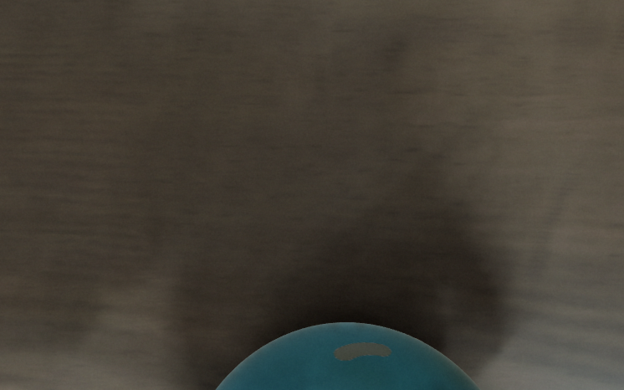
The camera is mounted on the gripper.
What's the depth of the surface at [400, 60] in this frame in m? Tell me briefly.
Looks like 0.125 metres.
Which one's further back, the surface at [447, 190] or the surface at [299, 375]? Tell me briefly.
That's the surface at [447, 190].
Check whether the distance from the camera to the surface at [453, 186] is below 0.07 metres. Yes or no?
No.
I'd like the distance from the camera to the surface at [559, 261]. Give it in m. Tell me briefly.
Its depth is about 0.121 metres.
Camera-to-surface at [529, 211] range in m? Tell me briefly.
I'd say 0.122 metres.
